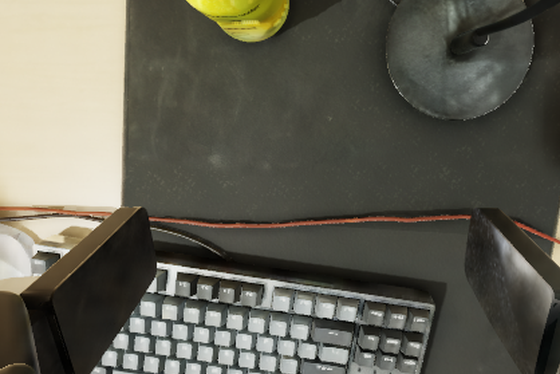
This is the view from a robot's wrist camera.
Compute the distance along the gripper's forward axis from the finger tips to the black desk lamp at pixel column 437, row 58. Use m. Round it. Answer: about 0.22m
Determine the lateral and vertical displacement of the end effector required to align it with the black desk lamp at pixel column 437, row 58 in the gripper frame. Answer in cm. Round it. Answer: 10cm to the right, then 4cm up
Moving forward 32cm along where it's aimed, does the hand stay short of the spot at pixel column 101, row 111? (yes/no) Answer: no
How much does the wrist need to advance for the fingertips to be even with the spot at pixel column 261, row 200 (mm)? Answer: about 213mm
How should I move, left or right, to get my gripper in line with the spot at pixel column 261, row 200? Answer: left
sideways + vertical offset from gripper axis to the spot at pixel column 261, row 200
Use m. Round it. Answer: 0.05m to the left, then 0.09m down
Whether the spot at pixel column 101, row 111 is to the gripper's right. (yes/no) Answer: no
